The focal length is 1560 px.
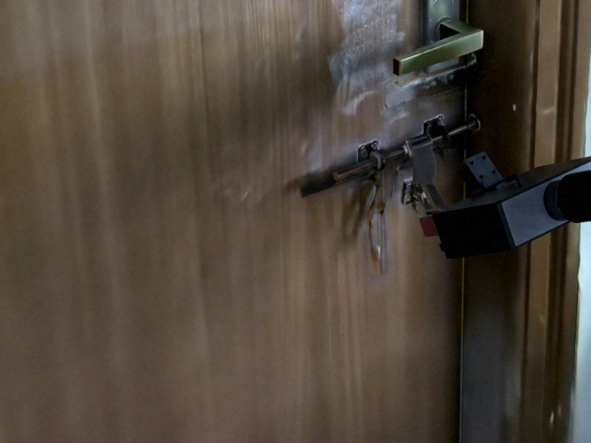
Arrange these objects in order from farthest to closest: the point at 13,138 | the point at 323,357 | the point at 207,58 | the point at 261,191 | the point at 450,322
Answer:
the point at 450,322 > the point at 323,357 > the point at 261,191 > the point at 207,58 > the point at 13,138

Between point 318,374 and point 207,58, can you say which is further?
point 318,374

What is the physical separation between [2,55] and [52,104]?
65 millimetres

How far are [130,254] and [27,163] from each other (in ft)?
0.48

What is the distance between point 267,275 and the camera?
4.830 feet

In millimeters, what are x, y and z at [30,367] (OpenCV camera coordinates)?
(-227, 125, 1333)

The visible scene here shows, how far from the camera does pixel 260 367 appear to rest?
4.955 ft

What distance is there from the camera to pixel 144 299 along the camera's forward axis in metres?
1.39

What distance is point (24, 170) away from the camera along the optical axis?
1258 millimetres

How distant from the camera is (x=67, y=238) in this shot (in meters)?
1.31

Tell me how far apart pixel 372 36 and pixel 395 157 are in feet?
0.41

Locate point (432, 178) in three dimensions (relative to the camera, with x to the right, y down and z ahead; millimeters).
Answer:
(133, -42, 1513)

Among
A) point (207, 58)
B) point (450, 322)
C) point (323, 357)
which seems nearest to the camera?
point (207, 58)

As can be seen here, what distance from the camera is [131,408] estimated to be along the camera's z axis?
1423 mm

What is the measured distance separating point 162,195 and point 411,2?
0.31m

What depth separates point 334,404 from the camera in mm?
1598

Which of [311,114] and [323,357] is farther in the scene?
[323,357]

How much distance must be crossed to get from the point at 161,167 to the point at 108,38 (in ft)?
0.45

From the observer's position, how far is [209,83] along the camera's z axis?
1346 mm

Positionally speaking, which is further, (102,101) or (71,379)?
(71,379)

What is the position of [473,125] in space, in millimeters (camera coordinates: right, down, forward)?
(178, -96, 1553)

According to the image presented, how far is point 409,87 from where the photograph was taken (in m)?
1.50

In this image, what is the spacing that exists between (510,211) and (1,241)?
42.9cm
